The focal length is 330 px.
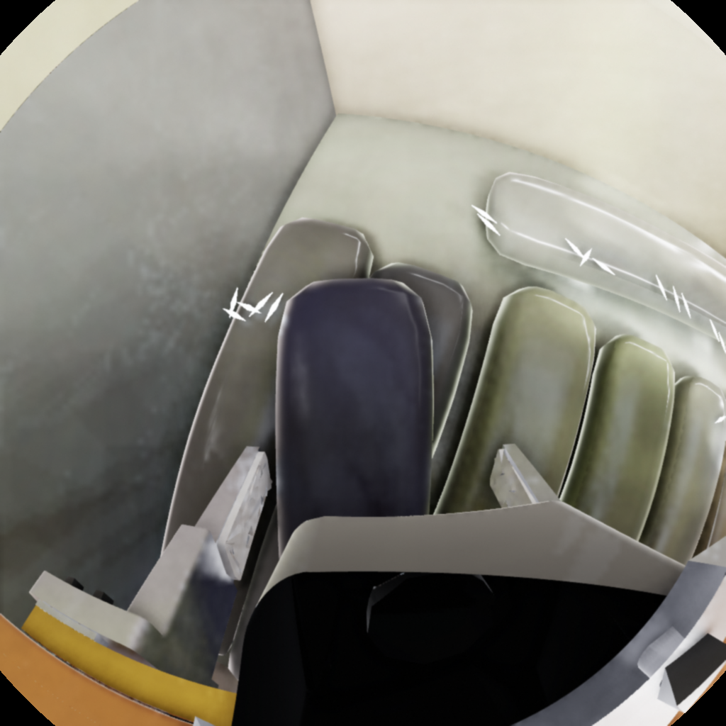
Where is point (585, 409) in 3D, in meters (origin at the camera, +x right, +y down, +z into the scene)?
(0.111, 0.023, 0.137)

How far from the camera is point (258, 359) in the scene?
0.13 meters

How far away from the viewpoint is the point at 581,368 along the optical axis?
115 mm

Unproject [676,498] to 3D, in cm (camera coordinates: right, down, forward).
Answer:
(15.3, 6.6, 9.8)

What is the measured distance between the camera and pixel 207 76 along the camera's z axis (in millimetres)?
82

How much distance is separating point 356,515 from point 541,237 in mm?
138

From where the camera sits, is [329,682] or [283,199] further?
[283,199]

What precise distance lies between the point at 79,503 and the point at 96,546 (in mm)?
28

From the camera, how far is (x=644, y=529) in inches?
4.14

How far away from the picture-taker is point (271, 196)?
0.539 ft

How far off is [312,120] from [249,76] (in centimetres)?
7.4

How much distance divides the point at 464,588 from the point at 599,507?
12.8 centimetres

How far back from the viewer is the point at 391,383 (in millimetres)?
94

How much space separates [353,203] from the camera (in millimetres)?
170

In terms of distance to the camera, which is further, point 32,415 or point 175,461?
point 175,461

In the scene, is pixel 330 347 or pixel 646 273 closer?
pixel 330 347

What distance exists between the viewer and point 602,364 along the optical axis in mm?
124
